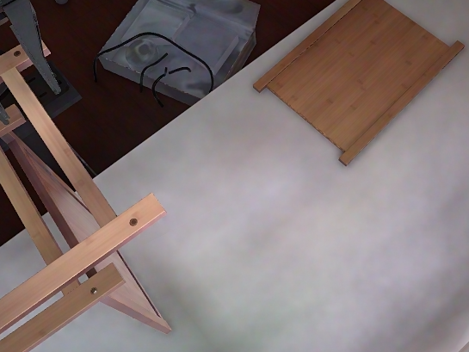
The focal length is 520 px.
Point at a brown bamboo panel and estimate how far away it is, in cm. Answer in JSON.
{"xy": [367, 49], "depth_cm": 97.0}
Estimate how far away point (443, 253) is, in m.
0.822
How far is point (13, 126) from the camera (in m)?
0.545
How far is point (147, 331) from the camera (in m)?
0.786
